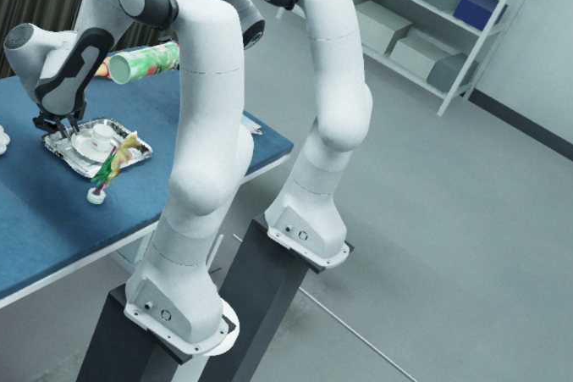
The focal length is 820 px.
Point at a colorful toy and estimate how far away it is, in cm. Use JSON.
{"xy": [120, 157], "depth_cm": 181.4}
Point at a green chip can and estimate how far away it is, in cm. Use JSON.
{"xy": [143, 62], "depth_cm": 192.5}
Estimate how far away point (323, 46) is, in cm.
175.1
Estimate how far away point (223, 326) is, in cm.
162.6
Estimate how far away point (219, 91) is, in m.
1.368
